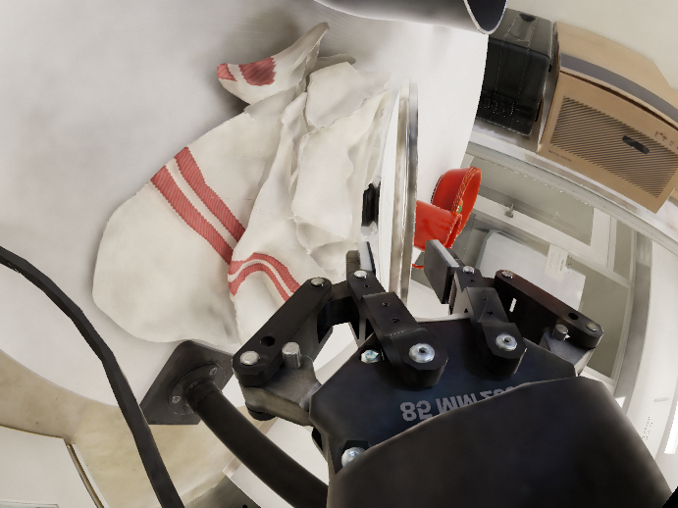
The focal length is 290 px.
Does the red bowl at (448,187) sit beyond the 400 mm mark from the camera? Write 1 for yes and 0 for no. 1
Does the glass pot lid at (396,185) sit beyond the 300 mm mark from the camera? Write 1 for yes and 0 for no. 0
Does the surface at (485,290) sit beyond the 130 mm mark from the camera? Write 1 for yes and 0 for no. 0
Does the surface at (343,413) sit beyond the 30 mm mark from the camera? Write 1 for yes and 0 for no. 1
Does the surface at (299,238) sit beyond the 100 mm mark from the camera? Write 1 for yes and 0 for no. 1
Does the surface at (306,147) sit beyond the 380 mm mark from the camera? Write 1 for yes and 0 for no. 0
